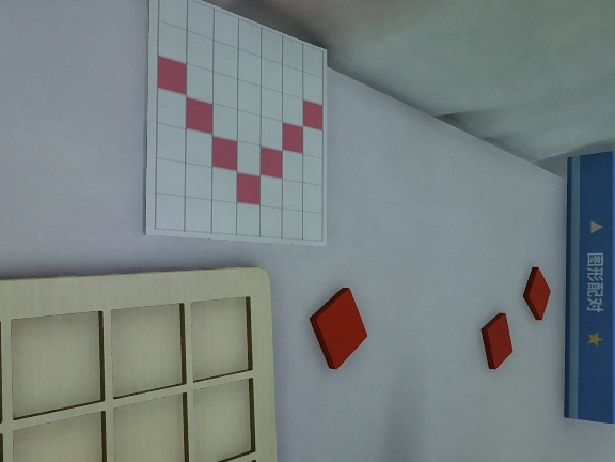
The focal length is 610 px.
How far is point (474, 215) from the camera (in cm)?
36.5
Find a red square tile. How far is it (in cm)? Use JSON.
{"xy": [497, 332], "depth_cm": 36.7}
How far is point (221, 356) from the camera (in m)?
0.22
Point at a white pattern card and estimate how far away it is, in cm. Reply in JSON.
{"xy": [247, 154], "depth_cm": 23.6}
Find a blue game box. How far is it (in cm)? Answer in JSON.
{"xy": [609, 237], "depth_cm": 44.2}
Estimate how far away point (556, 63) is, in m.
0.28
